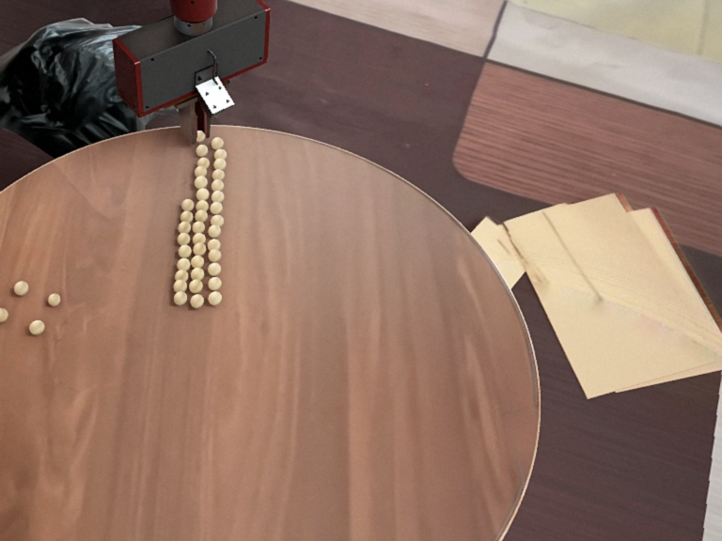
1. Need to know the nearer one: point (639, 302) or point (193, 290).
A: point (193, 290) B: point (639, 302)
A
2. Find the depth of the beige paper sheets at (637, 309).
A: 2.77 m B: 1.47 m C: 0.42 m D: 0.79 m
B
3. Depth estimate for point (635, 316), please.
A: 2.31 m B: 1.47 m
B
